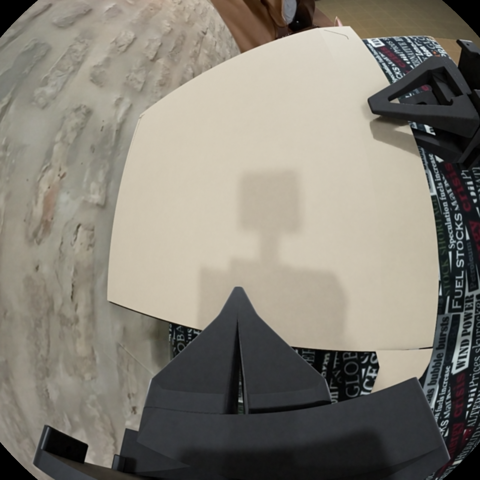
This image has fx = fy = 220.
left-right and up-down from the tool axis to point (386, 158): Right 4.0 in, up 2.9 in
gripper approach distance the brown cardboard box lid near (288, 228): 1.9 in
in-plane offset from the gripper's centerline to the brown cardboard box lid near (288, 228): Right 1.4 in, up 0.7 in
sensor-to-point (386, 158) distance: 4.6 in
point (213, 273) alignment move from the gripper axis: Left 0.8 in, down 1.1 in
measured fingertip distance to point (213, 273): 2.6 in
